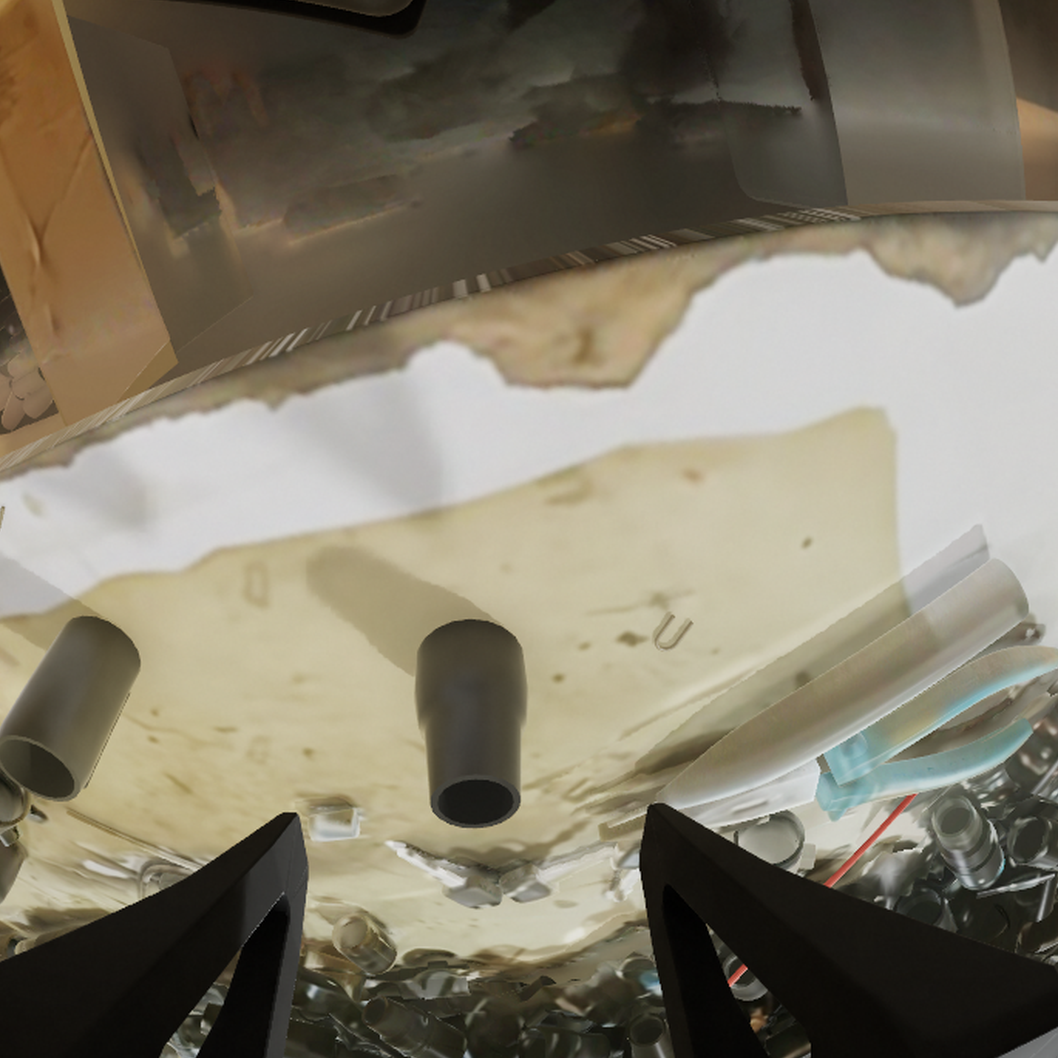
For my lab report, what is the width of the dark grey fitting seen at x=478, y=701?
0.023 metres
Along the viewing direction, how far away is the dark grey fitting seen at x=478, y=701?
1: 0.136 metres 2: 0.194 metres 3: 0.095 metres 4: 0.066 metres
1: 0.136 metres
